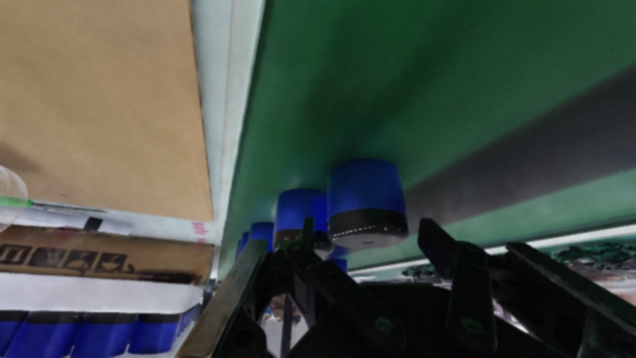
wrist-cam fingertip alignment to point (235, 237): left: 0.186 meters, down: 0.124 meters
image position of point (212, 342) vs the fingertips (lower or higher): lower
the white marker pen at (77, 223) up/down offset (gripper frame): down: 0.037 meters
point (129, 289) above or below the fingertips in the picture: below
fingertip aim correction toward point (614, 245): right: 0.376 meters, down: 0.092 meters
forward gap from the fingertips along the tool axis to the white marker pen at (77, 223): 0.074 meters
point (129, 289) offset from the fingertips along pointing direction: 0.105 meters
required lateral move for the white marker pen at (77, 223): left
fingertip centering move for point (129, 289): left: 0.299 meters, down: 0.152 meters
